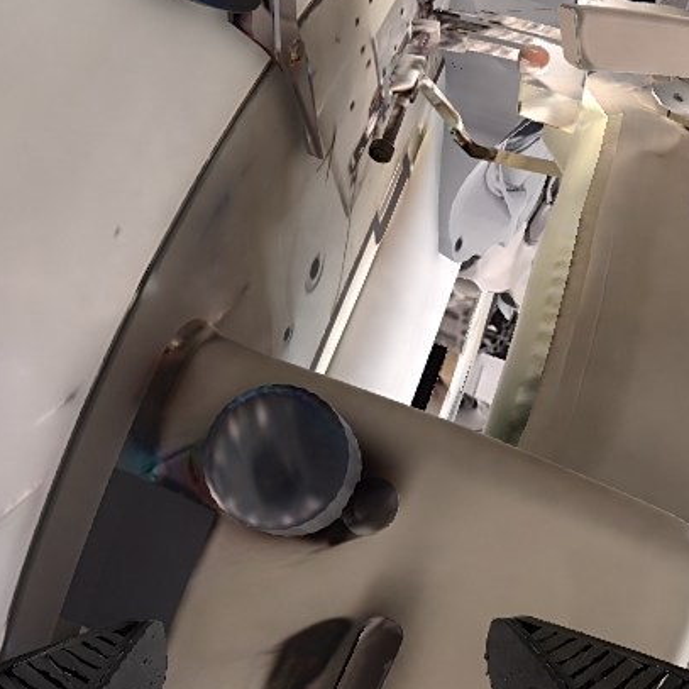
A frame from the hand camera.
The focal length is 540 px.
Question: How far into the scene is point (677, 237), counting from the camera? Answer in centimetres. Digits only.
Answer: 19.1

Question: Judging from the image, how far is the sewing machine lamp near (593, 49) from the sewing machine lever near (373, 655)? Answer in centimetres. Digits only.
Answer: 21.2

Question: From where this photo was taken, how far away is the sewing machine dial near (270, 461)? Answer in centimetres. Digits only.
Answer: 13.2

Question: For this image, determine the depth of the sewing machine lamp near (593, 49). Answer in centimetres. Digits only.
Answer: 16.7

